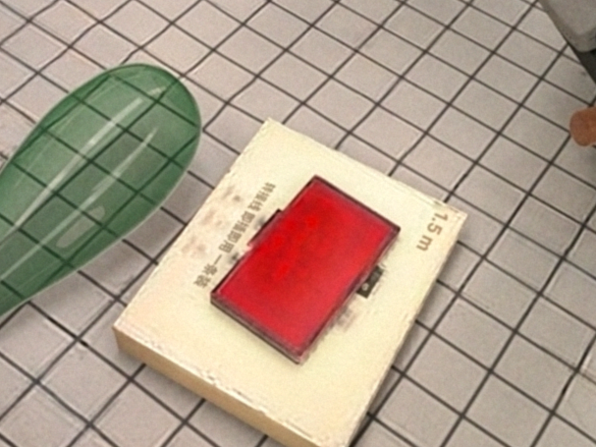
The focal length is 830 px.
camera to the cardboard box @ (289,436) distance pls
In centimeters, please. Answer in JSON.
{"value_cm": 52}
Tell me how far into the scene the red flat case @ (312,244) sits, measured from the camera. In centimeters, please. Answer in JSON.
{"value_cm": 56}
Determine the additional camera distance of the spot at (520,130) over the green spray bottle @ (102,172). In centimeters, please. Answer in JSON.
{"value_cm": 16}
Estimate how far from the lens the spot at (307,19) is. In centimeters, please. Answer in JSON.
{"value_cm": 74}
From the spot at (187,75), how far is the red flat case @ (312,244), in centimeters? Answer in JSON.
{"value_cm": 22}
Given the spot at (431,363) and the spot at (273,10), return the one farther from the camera. Answer in JSON.
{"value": "spot at (273,10)"}
Is the spot at (187,75) or the spot at (391,210) the nearer one? Answer in JSON.
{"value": "spot at (391,210)"}
